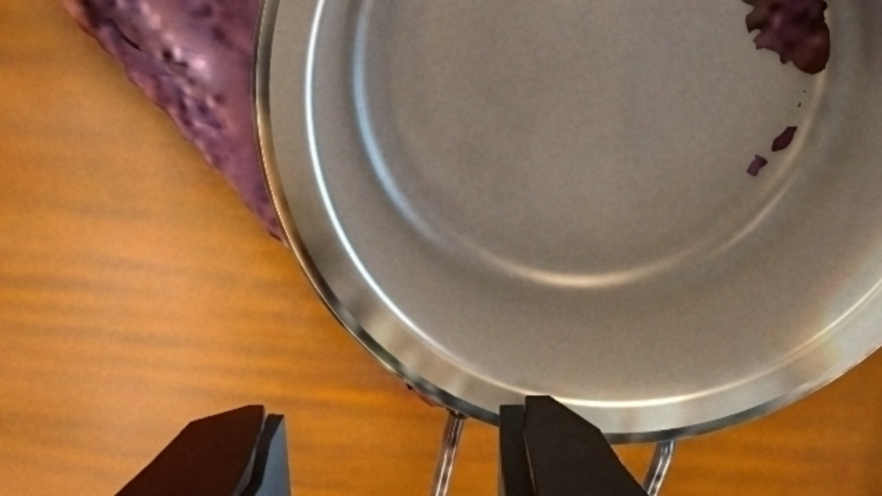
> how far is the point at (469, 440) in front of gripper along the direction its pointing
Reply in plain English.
59 millimetres forward.
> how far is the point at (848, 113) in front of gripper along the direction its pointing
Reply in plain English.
44 millimetres forward.
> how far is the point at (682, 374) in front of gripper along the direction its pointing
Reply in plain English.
19 millimetres forward.
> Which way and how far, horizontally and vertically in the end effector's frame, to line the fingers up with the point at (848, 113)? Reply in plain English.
Move the gripper 74 millimetres to the right and 39 millimetres up.
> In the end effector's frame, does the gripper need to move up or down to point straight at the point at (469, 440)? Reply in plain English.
Move down.
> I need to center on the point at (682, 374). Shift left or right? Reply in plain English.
Right!
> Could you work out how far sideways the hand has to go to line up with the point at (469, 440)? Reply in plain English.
Roughly 12 millimetres to the right.
